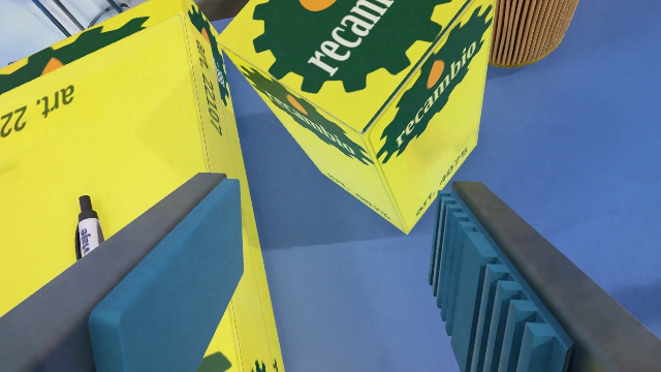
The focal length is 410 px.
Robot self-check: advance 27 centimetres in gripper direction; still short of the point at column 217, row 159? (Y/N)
N.
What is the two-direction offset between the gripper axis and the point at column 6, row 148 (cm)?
left: 20.0, down: 1.8
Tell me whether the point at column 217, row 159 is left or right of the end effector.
left
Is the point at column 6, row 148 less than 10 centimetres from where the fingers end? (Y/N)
N.
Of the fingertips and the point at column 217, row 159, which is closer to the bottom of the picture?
The fingertips.
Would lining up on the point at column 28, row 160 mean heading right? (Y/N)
N.
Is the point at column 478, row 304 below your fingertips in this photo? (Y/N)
Y.
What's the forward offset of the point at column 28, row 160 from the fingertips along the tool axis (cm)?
14.5
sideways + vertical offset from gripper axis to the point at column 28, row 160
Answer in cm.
left: 18.1, down: 2.3
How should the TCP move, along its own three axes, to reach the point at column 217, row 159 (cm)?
left: 6.6, down: 1.8, forward: 13.0
